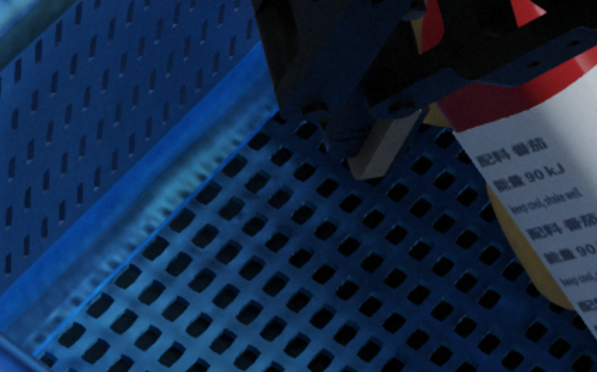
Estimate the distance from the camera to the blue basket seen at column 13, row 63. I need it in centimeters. It's roughly 75.6 cm from the lens.
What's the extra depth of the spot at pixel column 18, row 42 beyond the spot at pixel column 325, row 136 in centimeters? Just about 11.9 cm.
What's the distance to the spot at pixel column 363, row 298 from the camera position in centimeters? That's 85.3 cm.
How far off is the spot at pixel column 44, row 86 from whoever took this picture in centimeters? Estimated at 77.6 cm.
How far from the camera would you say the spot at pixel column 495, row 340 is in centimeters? About 86.3 cm from the camera.
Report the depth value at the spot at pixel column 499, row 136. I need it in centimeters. 76.2 cm from the camera.
